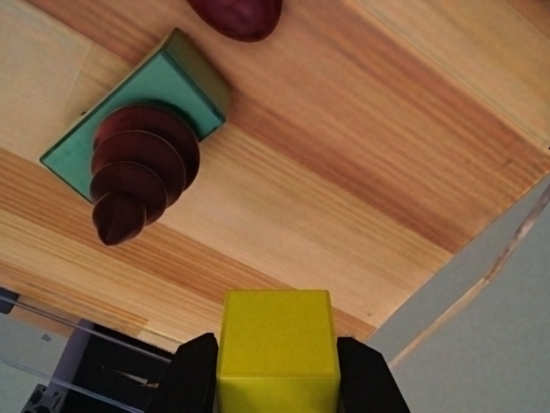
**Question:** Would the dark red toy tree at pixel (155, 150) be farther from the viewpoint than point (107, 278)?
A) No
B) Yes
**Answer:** A) No

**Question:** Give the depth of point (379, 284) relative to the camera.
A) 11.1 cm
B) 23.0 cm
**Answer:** B) 23.0 cm

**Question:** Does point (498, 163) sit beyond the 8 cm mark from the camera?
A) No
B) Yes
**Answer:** B) Yes

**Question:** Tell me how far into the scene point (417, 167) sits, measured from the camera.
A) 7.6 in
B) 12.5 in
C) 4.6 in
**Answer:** A) 7.6 in

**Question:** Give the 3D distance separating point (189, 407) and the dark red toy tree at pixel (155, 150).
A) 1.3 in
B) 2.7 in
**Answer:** B) 2.7 in

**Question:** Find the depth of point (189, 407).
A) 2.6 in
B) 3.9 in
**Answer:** B) 3.9 in

